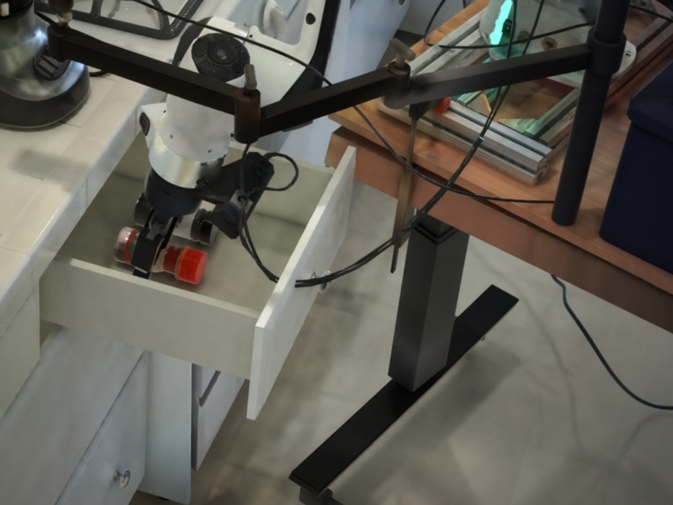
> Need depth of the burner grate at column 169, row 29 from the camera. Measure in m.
2.2 m
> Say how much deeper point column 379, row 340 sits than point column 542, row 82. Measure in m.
0.8 m
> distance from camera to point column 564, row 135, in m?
2.3 m
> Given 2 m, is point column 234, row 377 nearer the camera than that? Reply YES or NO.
NO
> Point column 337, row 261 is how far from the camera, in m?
3.3 m
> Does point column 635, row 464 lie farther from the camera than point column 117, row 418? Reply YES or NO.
YES
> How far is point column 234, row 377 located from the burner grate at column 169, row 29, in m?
0.8 m
